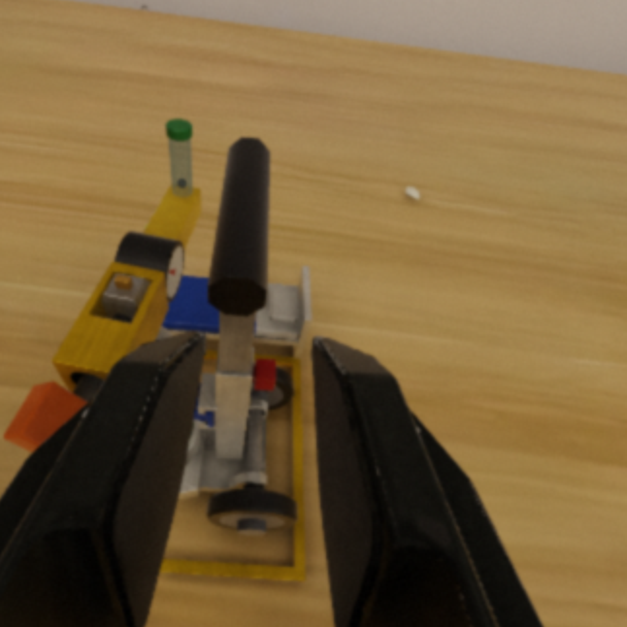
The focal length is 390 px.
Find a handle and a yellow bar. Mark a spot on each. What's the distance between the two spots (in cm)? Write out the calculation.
Handle: at (247, 278), depth ≈ 8.2 cm
Yellow bar: at (90, 332), depth ≈ 11.7 cm
Gap across the image ≈ 5.0 cm
Depth gap = 11.7 − 8.2 = 3.5 cm
Distance = √(gap across the image² + depth gap²) = √(5.0² + 3.5²) = 6.1 cm
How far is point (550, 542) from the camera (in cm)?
23.3
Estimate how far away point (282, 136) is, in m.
0.518
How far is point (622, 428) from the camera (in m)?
0.286
